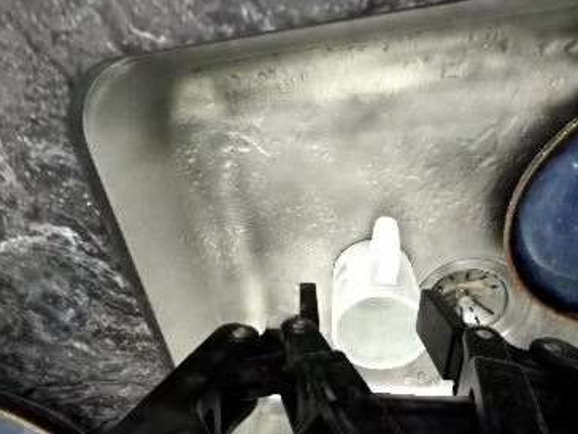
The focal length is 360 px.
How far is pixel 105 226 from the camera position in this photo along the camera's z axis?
0.232 m

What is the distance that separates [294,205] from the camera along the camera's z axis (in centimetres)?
35.9

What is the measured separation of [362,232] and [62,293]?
25.7cm

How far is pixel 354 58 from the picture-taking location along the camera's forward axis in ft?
0.958

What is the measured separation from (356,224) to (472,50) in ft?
0.549

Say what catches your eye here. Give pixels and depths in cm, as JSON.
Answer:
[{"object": "white mug", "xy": [364, 290], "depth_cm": 28.5}]

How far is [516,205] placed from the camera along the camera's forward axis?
30.2cm

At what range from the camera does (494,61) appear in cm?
28.7

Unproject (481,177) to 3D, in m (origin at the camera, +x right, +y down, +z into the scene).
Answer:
(0.172, -0.033, 0.324)

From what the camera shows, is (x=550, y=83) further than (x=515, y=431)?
Yes

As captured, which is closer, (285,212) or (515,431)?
(515,431)

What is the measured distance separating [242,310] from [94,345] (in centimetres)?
16.3

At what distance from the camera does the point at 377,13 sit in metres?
0.168

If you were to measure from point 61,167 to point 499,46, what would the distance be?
1.011 feet

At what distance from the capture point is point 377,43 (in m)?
0.279

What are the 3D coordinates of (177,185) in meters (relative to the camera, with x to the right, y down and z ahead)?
(-0.097, -0.025, 0.326)

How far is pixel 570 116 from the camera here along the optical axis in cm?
29.6

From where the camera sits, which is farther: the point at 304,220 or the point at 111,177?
the point at 304,220
